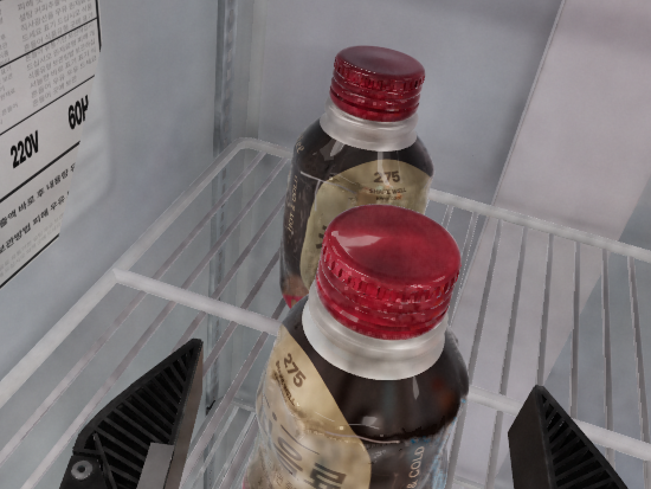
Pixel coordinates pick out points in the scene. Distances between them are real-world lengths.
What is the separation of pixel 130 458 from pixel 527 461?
112mm

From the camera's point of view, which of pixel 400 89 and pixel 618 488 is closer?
pixel 618 488

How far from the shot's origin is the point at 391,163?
271 millimetres

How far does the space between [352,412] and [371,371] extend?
0.012 meters

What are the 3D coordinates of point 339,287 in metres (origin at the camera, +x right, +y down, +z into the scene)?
(0.004, 0.011, 0.170)

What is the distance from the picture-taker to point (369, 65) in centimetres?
26.2

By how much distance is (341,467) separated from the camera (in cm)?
18.9

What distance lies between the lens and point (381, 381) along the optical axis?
7.03 inches

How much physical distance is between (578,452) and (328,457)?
70mm

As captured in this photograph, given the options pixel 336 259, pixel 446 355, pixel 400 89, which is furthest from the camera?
pixel 400 89

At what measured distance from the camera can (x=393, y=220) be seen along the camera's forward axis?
0.183 metres

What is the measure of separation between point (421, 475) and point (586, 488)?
0.150 feet

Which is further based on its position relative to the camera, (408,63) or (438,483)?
(408,63)

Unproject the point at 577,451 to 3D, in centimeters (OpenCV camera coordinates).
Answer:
(7.0, 5.8, 18.4)

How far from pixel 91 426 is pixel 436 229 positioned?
10.5cm

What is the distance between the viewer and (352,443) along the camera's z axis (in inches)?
7.05

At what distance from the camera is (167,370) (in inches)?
7.38

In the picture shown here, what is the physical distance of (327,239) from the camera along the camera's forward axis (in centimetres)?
17.4

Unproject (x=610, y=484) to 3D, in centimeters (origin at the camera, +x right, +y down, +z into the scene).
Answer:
(7.8, 6.6, 18.0)

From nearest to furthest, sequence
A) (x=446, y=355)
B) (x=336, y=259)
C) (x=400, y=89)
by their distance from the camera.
(x=336, y=259) < (x=446, y=355) < (x=400, y=89)

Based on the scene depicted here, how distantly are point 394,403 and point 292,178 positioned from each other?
0.456 ft

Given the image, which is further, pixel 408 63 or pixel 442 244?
pixel 408 63

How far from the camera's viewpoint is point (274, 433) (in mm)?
202
